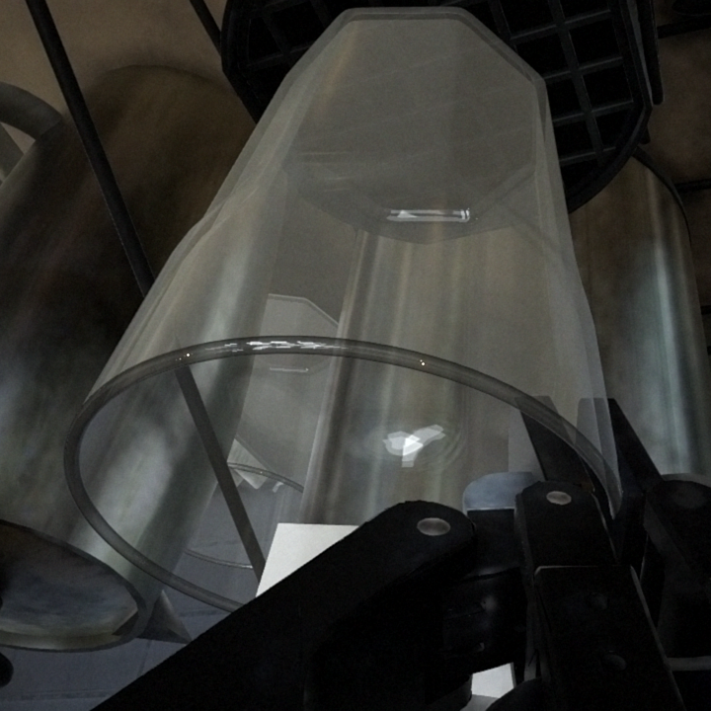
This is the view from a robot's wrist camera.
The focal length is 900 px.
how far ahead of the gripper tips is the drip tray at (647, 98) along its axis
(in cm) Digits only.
8.4
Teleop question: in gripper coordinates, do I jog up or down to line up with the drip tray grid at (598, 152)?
up
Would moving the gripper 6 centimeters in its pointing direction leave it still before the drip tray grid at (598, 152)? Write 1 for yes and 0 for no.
1
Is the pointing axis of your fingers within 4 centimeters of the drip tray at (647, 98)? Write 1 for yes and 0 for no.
0
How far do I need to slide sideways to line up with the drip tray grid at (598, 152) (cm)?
right: 2.9
